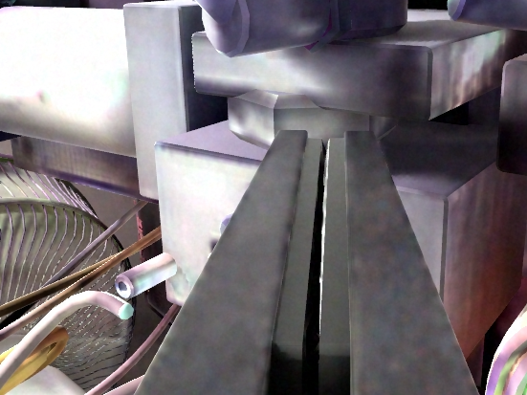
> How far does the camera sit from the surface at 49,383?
It's about 16.8 in away.
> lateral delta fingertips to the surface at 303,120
0.2 in to the left.
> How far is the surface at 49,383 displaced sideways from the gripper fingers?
Roughly 7.1 in to the left for the surface at 49,383.
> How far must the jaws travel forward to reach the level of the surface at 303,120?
Still 1.2 in.
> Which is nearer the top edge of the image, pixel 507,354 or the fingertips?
The fingertips are closer to the top edge than pixel 507,354.
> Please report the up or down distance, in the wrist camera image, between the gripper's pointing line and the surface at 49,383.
Around 9.0 in down, I think.
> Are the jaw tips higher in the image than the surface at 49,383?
Yes.
